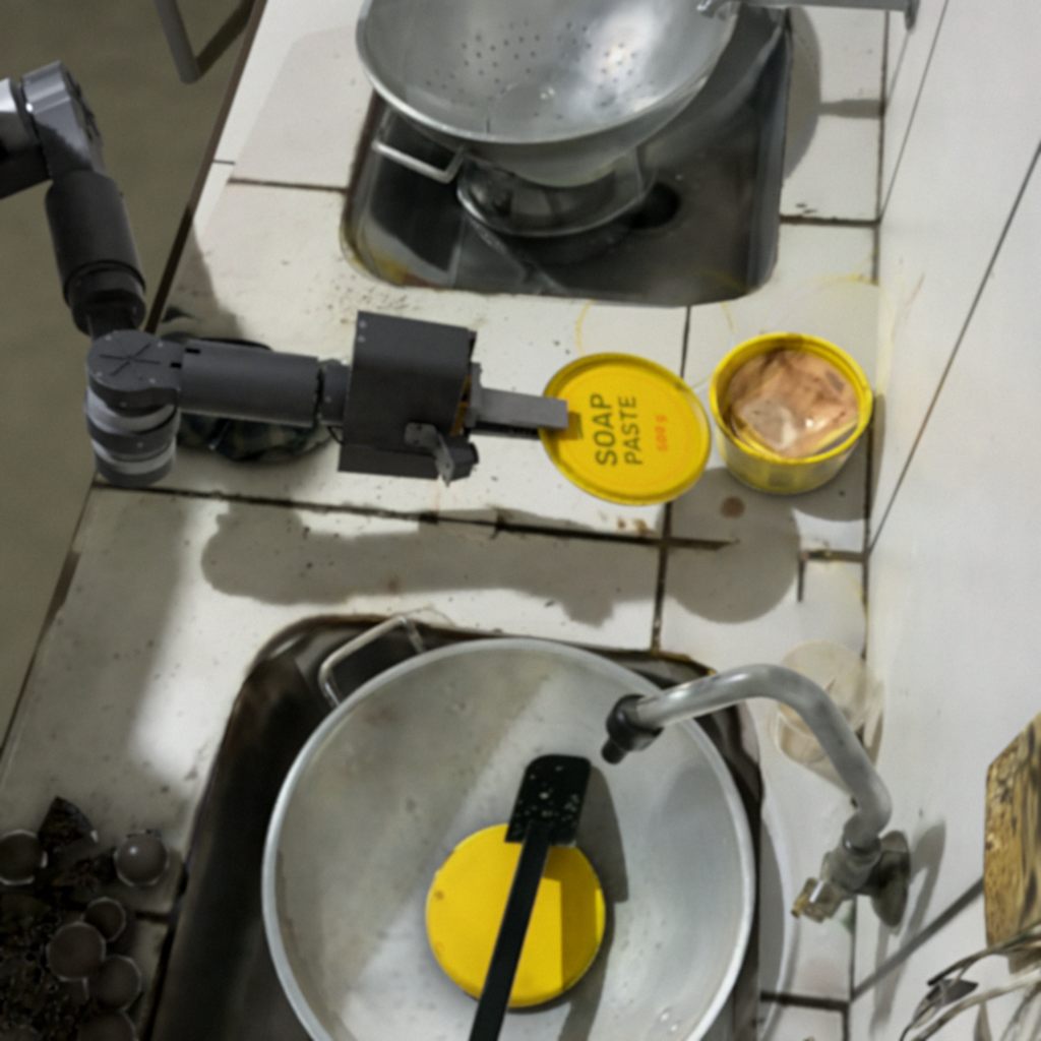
Along the camera's viewing axis, the yellow soap tub at (813, 391) is 1.046 m out.
The yellow soap tub at (813, 391) is approximately 0.120 m in width.
The distance between the lens and the silver sink faucet at (638, 718) is 0.638 m.
